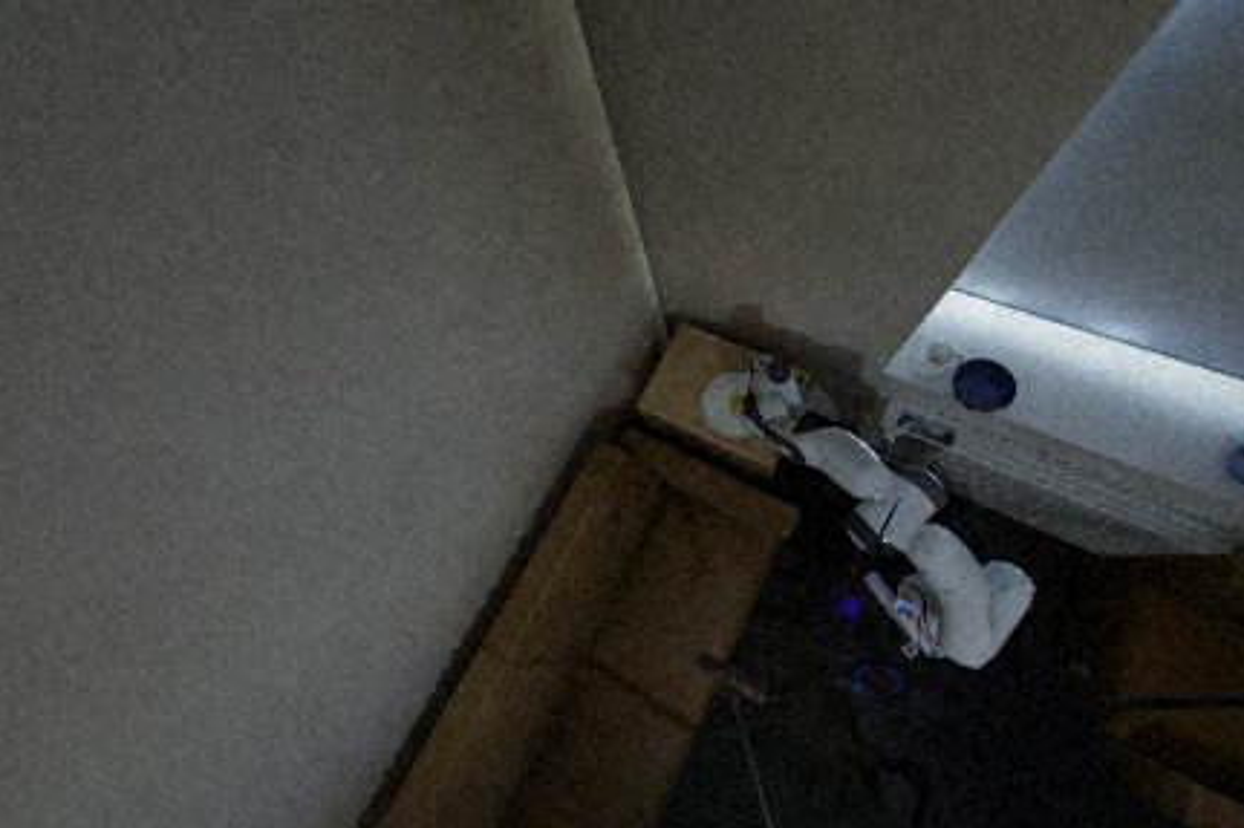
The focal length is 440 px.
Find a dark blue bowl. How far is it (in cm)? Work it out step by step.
Pixel: (979, 376)
Edge pixels: (984, 357), (984, 412)
Size in the image = 412 - 357 = 55 px
Physical size ≈ 18.5 cm
Depth = focal length · physical size / size in the image = 440 · 18.5 / 55 = 148.0 cm
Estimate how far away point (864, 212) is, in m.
1.01
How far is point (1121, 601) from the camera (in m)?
1.60
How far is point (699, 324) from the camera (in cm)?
194.0
